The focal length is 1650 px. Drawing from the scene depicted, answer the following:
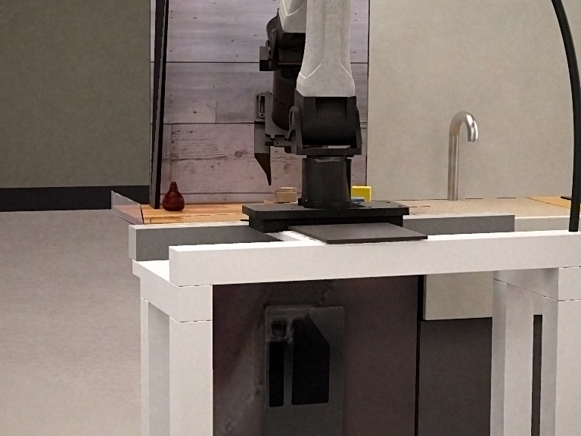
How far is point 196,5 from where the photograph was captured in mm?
2376

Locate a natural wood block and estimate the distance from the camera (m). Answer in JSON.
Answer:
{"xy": [279, 197], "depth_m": 2.332}

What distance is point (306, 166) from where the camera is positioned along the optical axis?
2.013 meters

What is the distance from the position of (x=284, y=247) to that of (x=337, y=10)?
12.43 inches

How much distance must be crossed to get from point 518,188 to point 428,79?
229 mm

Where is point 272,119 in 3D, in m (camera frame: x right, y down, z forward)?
(-0.025, -0.138, 2.298)

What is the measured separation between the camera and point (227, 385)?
7.302ft

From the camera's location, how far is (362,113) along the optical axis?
2472mm

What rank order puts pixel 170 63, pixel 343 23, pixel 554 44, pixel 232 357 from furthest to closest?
pixel 554 44, pixel 170 63, pixel 232 357, pixel 343 23

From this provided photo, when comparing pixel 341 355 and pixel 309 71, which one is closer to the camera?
pixel 309 71

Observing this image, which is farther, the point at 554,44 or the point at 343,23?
the point at 554,44

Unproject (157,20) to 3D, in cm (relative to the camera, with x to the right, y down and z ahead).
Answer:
(-18.9, -28.1, 235.2)

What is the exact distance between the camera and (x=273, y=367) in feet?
7.337

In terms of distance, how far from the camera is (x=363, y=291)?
2.270 m

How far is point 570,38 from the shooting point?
6.469ft

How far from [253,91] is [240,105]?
2.8cm

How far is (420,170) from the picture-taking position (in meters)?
2.512

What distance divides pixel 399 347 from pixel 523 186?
0.414 meters
